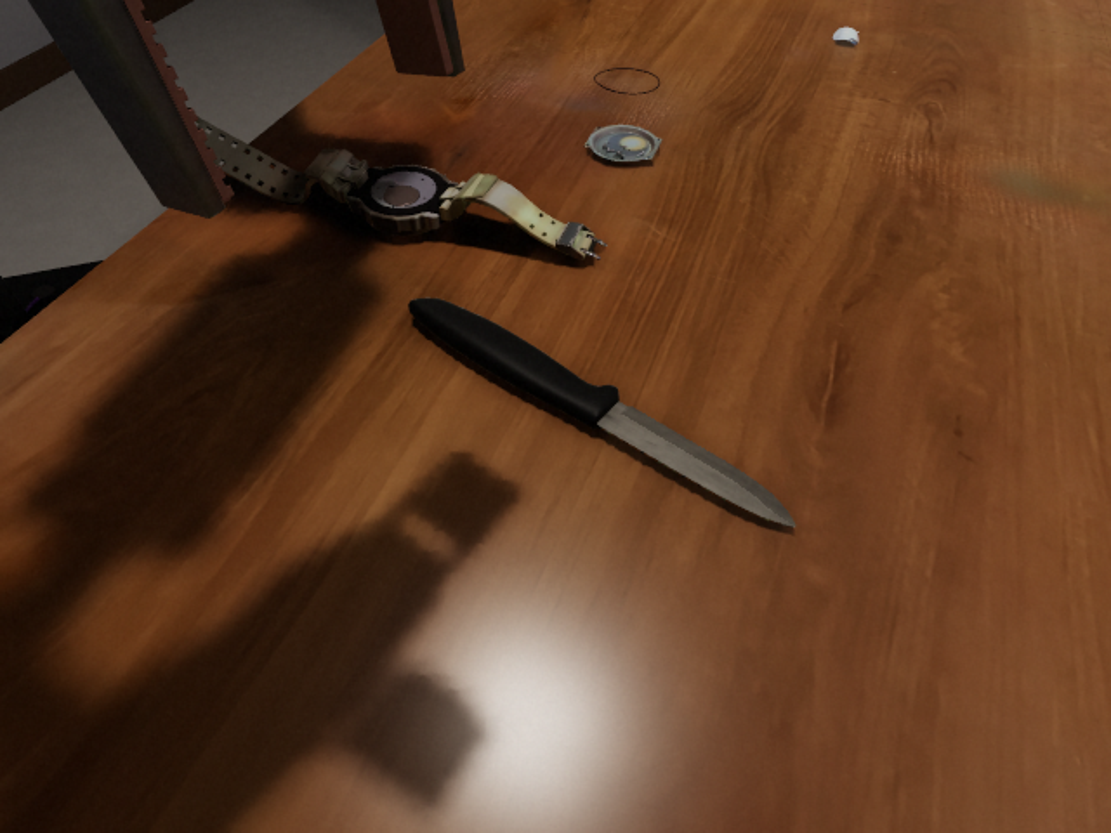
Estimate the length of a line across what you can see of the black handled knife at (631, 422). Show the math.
Physical span: about 18.9 cm
Endpoints: (409, 303), (781, 503)
Span in the image = sqrt((781 - 409)^2 + (503 - 303)^2) = 422 px
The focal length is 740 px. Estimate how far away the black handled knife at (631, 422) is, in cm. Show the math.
Distance = focal length * physical span / span in the image = 740 * 18.9 / 422 = 33.1 cm
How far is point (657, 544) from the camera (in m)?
0.283
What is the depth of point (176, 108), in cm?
14.5
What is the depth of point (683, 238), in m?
0.409
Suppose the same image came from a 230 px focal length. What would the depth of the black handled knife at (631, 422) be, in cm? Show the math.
Distance = focal length * physical span / span in the image = 230 * 18.9 / 422 = 10.3 cm
